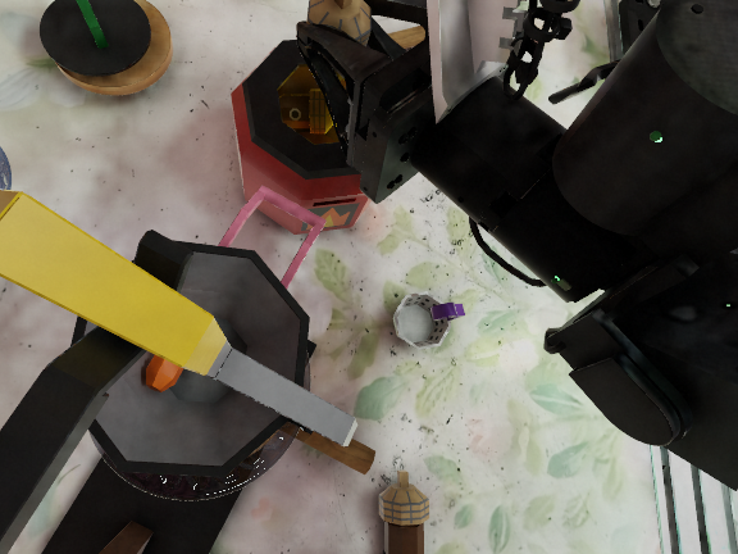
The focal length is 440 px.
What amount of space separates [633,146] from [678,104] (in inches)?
0.70

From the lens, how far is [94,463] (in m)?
0.321

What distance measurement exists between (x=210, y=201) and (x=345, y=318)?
15.9cm

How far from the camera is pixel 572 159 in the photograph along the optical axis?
0.170 metres

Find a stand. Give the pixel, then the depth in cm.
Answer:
(10, 502), 6.7 cm

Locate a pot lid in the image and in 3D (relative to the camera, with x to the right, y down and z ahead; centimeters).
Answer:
(114, 36), at (-21.8, -20.5, 36.5)

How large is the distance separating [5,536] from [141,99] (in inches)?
16.47

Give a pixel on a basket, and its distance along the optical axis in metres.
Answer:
(429, 313), 0.408 metres

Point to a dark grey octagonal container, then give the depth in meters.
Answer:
[260, 355], 0.190 meters

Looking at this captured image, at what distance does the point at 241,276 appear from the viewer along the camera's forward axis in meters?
0.183

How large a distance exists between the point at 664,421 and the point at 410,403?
23.0cm

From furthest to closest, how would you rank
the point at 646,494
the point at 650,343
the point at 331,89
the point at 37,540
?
the point at 646,494, the point at 37,540, the point at 331,89, the point at 650,343

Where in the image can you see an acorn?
[410,499]

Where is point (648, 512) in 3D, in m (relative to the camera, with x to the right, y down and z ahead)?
(0.246, 0.208, 0.413)

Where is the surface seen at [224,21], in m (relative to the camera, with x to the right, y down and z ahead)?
(-0.145, -0.256, 0.436)

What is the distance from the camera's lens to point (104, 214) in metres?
0.365

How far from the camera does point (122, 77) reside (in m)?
0.367

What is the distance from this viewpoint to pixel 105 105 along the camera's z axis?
15.27 inches

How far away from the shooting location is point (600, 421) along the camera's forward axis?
0.423 meters

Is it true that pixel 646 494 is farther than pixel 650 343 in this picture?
Yes

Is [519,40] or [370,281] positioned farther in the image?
[370,281]

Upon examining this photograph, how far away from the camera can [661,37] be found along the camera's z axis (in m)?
0.132
